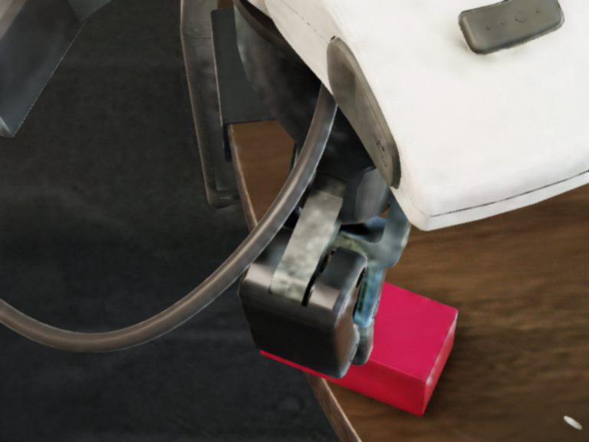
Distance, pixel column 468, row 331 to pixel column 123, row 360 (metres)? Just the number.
1.146
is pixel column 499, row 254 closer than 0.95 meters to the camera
yes
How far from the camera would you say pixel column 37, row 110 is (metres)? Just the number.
1.912
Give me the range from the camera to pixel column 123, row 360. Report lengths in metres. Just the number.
1.779
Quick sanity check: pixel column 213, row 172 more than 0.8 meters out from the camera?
yes
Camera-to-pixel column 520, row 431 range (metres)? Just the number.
0.639
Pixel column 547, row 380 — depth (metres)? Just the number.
0.648
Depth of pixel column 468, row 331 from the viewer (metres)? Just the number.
0.657
